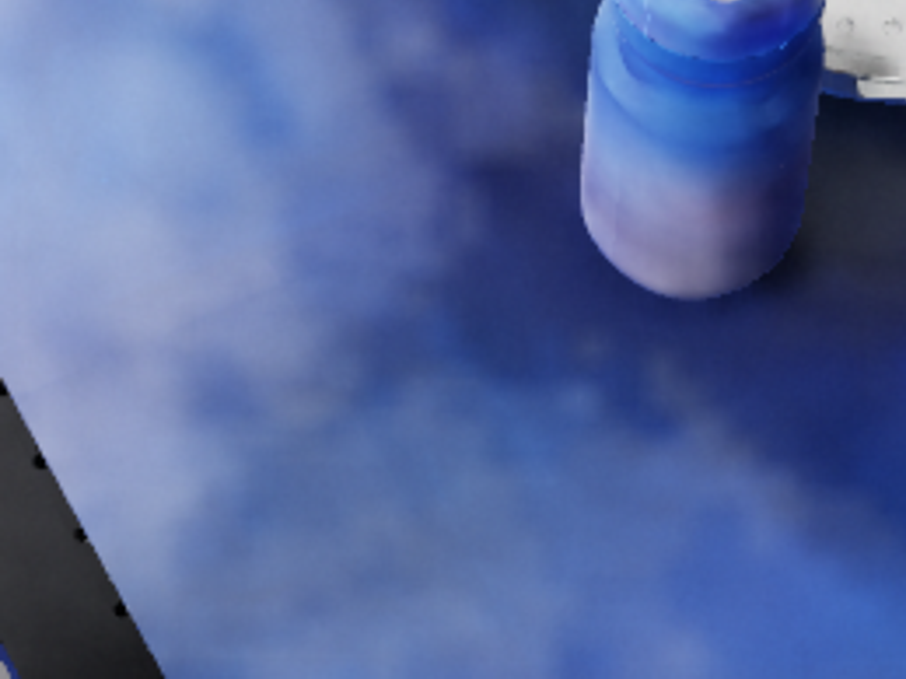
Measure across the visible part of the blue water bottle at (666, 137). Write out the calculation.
Real size ≈ 7.4 cm
Edges: (584, 126), (810, 158)
Size in the image = sqrt((810 - 584)^2 + (158 - 126)^2) = 228 px
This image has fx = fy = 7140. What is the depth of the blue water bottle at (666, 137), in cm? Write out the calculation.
Distance from the camera = focal length * real size / size in the image = 7140 * 7.4 / 228 = 231.7 cm
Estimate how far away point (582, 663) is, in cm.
228.8
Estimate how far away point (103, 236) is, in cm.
235.7
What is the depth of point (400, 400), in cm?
233.3
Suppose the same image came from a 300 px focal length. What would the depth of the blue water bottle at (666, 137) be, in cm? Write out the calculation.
Distance from the camera = focal length * real size / size in the image = 300 * 7.4 / 228 = 9.7 cm
